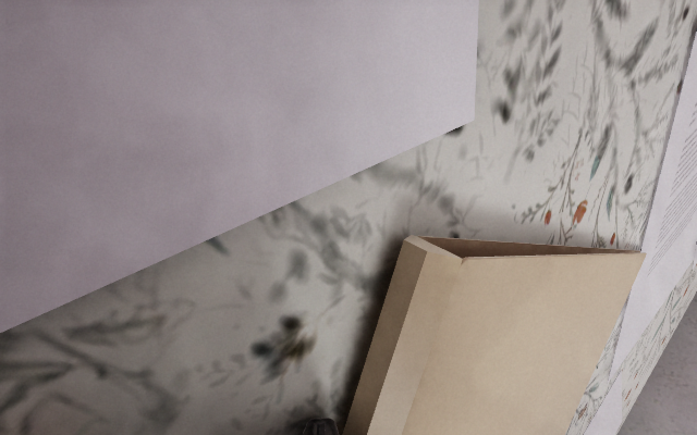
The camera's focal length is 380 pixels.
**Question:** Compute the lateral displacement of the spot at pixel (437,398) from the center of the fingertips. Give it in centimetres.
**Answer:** 3cm to the right.

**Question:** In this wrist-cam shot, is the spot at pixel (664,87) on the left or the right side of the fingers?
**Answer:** Right.

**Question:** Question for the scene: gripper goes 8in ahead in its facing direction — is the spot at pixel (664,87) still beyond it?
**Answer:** No.

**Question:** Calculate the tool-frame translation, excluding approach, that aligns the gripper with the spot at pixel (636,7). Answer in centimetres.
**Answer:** 11cm to the right, then 10cm up.

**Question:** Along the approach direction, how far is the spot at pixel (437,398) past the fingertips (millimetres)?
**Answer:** 6mm.

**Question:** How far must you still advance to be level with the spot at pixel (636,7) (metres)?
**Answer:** 0.08m.

